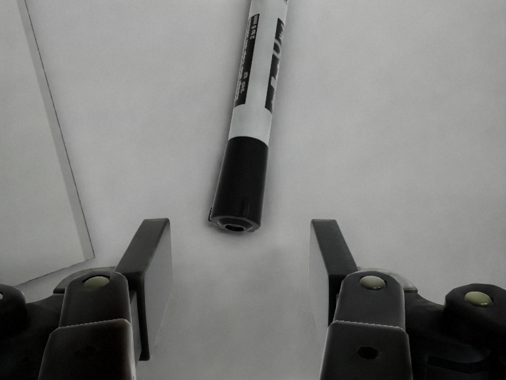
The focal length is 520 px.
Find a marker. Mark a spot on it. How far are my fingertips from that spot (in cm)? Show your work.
Where the fingertips would meet: pixel (240, 249), depth ≈ 14.8 cm
Marker: pixel (261, 74), depth ≈ 20.5 cm
Ahead = object depth - fingertip depth = 20.5 - 14.8 = 5.7 cm
Right of the fingertips ≈ 0.7 cm
Down from the fingertips ≈ -6.2 cm
Straight-line distance = √(ahead² + right² + down²) = √(5.7² + 0.7² + (-6.2)²) = 8.5 cm
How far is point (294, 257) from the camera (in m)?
0.196
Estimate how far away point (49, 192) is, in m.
0.205
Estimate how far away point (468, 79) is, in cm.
22.2
